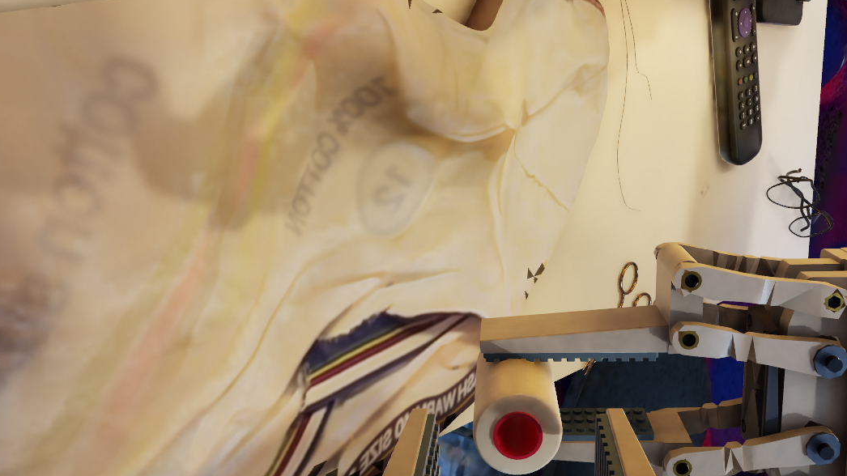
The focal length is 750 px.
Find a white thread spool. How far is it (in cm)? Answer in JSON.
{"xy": [529, 405], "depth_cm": 20.8}
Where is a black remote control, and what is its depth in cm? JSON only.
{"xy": [730, 10], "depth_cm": 61.8}
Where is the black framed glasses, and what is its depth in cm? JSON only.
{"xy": [796, 189], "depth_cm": 74.9}
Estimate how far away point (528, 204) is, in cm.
48.2
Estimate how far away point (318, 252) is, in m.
0.370
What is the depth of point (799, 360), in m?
0.226
